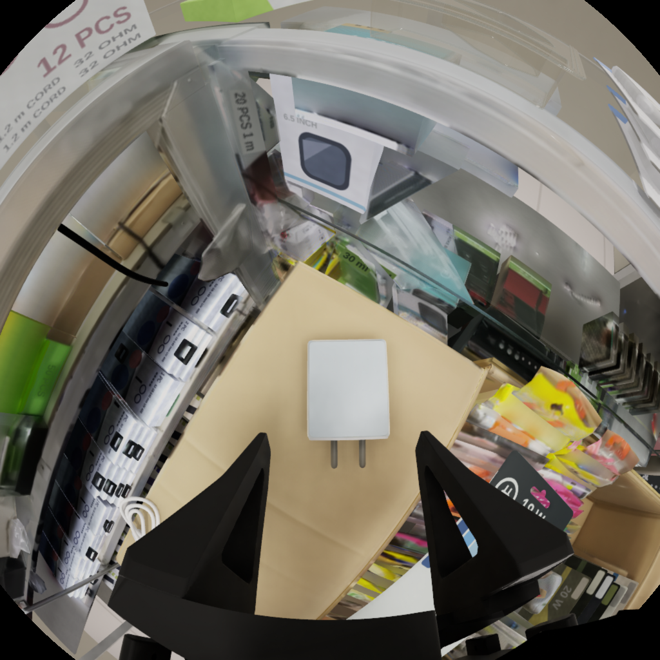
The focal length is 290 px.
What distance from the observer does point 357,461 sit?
167 mm

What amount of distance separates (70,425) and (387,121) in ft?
1.26

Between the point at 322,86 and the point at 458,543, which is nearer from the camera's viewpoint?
the point at 458,543

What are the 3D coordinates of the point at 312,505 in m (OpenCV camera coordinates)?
(-0.011, 0.112, 0.159)

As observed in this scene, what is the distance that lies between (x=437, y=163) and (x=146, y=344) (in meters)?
0.50

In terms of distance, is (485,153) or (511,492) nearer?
(511,492)

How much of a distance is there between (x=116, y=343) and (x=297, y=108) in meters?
0.51

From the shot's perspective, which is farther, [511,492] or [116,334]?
[116,334]

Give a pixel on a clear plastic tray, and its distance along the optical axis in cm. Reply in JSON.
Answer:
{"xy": [434, 22], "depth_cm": 6.8}

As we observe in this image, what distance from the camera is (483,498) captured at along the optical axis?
0.211ft

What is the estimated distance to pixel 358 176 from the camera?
0.23 metres

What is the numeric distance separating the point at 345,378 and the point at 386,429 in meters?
0.04

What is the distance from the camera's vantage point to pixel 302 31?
10.1cm

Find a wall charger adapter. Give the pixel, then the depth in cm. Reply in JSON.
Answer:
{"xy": [358, 379], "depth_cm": 15.8}

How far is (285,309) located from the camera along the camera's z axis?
0.645 ft

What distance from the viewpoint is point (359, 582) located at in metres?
0.15

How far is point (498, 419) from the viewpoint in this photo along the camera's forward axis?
18.2 cm

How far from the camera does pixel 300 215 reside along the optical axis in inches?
13.21

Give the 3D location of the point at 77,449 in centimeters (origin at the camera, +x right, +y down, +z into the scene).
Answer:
(-50.1, 23.7, 37.8)
